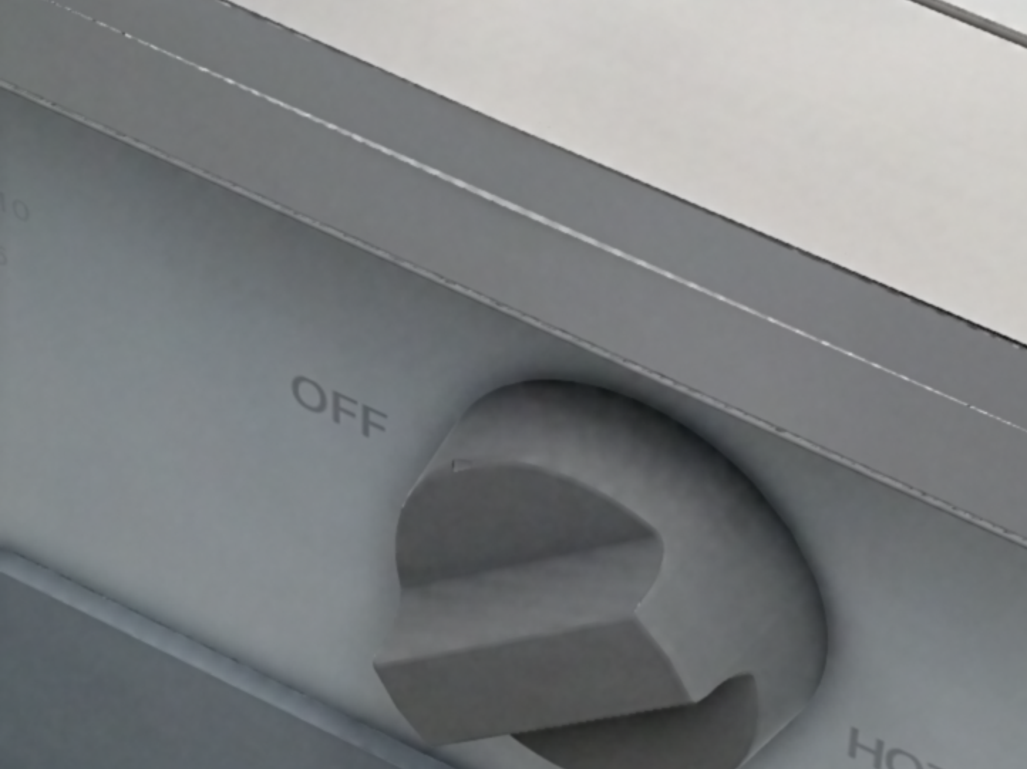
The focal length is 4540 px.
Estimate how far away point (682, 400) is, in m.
0.45
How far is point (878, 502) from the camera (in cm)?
44.6
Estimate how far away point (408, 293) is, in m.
0.46
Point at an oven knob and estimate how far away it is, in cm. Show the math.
Pixel: (579, 565)
Endpoints: (395, 539), (827, 638)
Size in pixels = √((827 − 395)² + (638 − 539)²) = 443 px
Physical size ≈ 4.7 cm
Distance = focal length × physical size / size in pixels = 4540 × 4.7 / 443 = 48.2 cm
